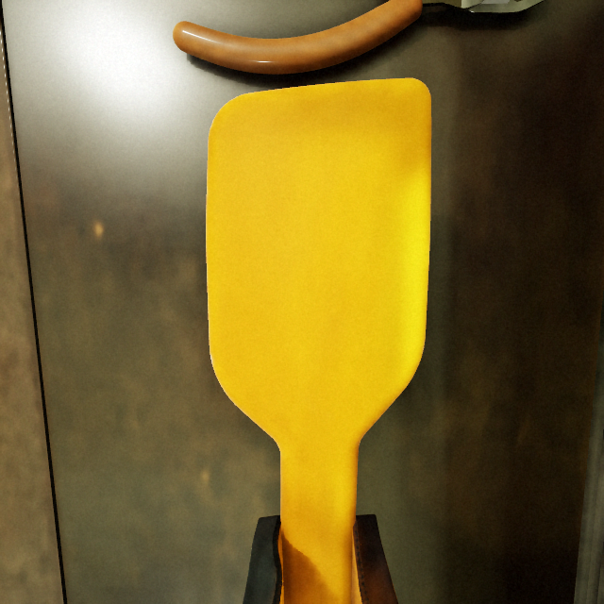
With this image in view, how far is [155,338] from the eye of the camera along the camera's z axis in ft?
0.513

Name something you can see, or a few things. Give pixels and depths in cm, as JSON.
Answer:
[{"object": "spatula", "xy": [296, 202], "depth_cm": 9.1}]

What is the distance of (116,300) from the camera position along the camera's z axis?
0.155m

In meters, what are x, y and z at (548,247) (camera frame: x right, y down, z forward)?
(0.093, -0.020, 0.149)

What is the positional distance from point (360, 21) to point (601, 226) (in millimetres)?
114

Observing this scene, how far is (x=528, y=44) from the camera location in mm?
139

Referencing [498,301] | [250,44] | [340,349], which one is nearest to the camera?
[340,349]

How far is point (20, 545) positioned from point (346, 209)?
0.656 feet

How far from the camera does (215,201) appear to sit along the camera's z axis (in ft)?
0.308

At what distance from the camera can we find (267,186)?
91mm

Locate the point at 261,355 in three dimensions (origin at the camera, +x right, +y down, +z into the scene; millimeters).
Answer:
(-10, 13, 95)

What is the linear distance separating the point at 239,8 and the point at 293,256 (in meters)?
0.106

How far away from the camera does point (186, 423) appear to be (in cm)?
16.1

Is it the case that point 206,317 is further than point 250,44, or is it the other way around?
point 206,317

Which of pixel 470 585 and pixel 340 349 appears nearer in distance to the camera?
pixel 340 349

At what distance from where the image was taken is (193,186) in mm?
148

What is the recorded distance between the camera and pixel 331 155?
89 millimetres
